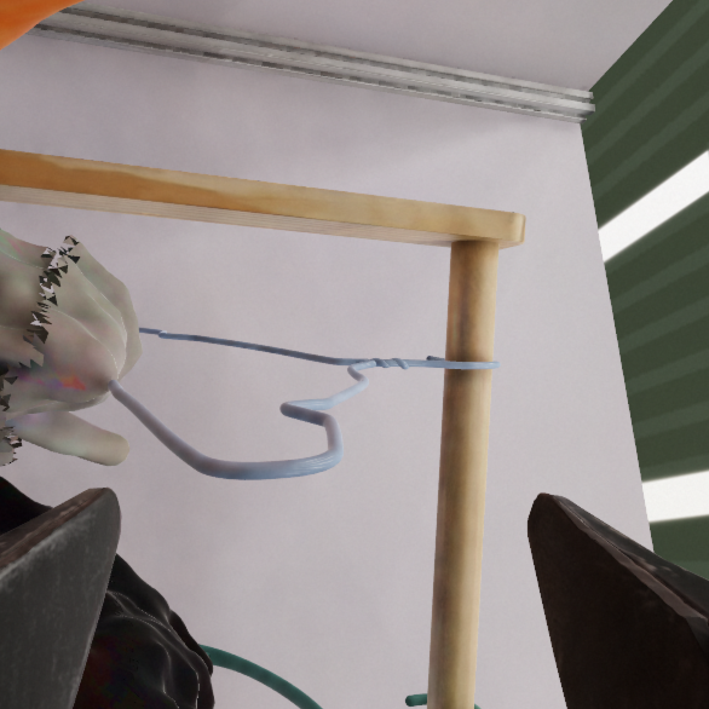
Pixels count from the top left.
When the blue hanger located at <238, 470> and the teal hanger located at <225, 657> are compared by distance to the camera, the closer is the blue hanger.
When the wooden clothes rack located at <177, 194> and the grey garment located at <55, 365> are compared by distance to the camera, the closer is the grey garment.
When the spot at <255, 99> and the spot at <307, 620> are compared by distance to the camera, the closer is the spot at <307, 620>.
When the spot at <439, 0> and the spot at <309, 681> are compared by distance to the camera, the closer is the spot at <309, 681>.
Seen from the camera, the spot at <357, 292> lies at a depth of 0.77m.
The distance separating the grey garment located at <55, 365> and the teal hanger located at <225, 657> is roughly 0.33m.
